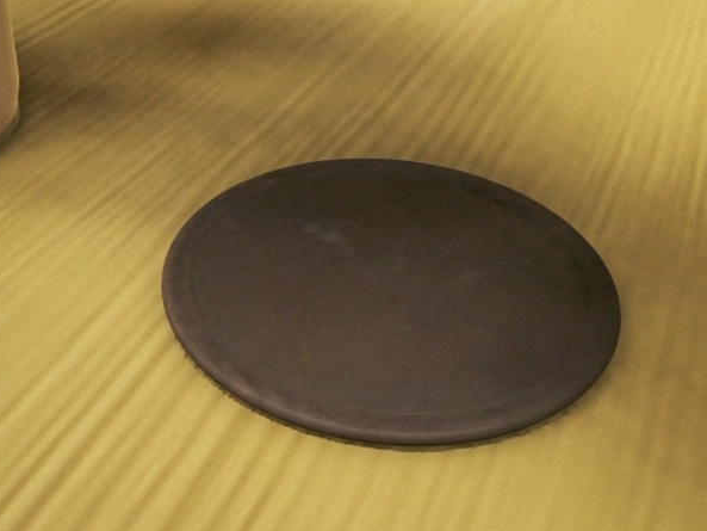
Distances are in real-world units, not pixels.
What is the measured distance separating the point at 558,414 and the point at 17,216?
0.134 m

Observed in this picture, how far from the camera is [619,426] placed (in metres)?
0.197

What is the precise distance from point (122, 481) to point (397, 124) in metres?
0.146

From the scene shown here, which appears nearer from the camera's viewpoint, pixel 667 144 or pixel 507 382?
pixel 507 382

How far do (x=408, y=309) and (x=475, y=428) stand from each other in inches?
1.45

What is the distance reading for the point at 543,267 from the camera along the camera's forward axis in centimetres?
23.3

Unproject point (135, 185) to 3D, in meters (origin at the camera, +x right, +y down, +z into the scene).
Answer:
(-0.056, -0.020, 0.255)

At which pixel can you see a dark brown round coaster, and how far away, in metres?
(274,304), 0.216 metres

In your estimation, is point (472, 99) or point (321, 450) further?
point (472, 99)

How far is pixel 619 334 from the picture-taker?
0.215m

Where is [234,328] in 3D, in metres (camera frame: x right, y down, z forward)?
(-0.025, 0.013, 0.209)

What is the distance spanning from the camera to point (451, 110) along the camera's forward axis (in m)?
0.298

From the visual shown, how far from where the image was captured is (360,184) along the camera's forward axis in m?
0.257

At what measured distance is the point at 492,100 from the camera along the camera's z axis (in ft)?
0.999

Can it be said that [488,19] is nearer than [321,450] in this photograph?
No

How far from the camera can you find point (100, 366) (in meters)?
0.200

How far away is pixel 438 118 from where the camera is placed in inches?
11.55

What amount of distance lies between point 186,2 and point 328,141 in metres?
0.107
